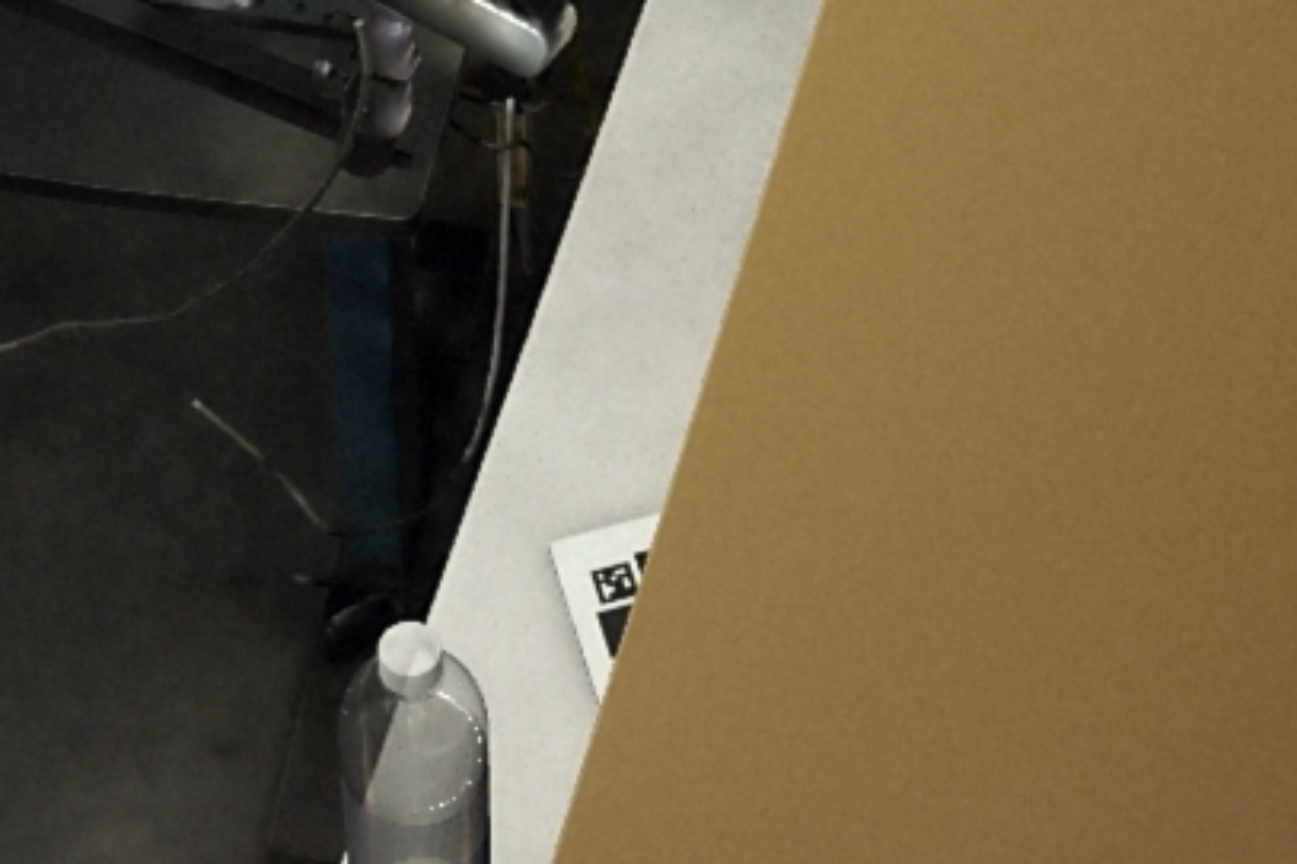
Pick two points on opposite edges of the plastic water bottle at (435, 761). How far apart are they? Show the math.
Physical size ≈ 7.2 cm
Endpoints: (340, 761), (490, 761)
Size in pixels = 490 - 340 = 150 px
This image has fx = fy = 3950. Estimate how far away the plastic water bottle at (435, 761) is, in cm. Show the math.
Distance from the camera = focal length · physical size / size in pixels = 3950 · 7.2 / 150 = 189.6 cm
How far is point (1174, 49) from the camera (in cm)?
81.4
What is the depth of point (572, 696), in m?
2.145
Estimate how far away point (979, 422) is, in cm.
75.4
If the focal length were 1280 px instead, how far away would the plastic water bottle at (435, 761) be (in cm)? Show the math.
Distance from the camera = focal length · physical size / size in pixels = 1280 · 7.2 / 150 = 61.4 cm
